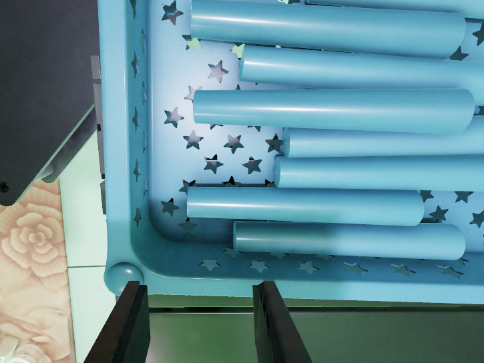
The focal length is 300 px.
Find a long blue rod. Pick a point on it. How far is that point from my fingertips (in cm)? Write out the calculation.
Where the fingertips would meet: pixel (201, 312), depth: about 11.6 cm
Long blue rod: pixel (373, 35), depth: about 14.5 cm
Ahead = object depth - fingertip depth = 14.5 - 11.6 = 2.9 cm
Right of the fingertips: about 8.2 cm
Down from the fingertips: about -12.0 cm
Straight-line distance = sqrt(ahead^2 + right^2 + down^2) = sqrt(2.9^2 + 8.2^2 + (-12.0)^2) = 14.8 cm
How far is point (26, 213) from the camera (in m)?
0.705
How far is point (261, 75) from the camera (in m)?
0.153
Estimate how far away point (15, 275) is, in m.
0.746
